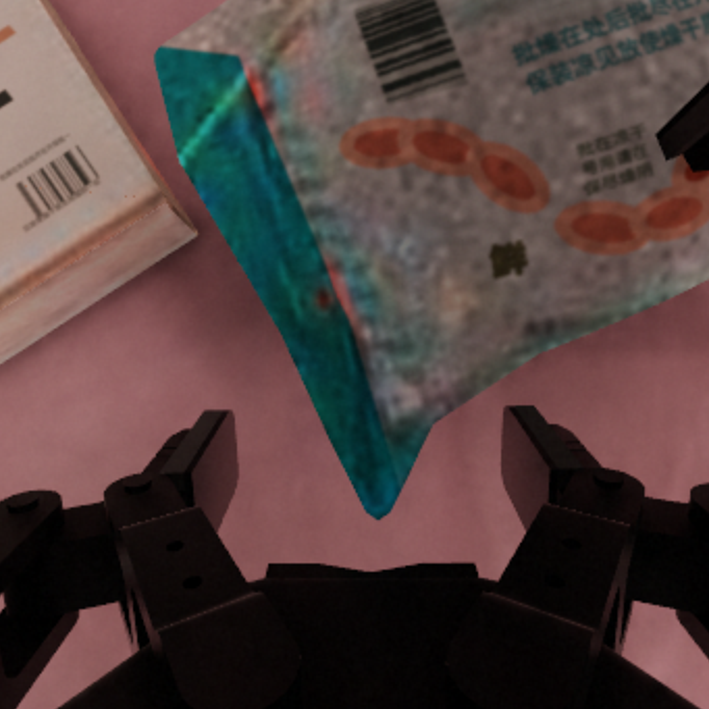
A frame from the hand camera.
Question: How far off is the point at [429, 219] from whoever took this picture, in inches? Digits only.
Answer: 6

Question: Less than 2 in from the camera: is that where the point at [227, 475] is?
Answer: no

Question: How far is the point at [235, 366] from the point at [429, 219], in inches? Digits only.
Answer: 5

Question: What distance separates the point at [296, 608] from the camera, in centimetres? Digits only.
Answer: 8

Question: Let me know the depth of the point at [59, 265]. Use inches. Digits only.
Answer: 8

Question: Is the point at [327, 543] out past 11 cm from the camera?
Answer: yes

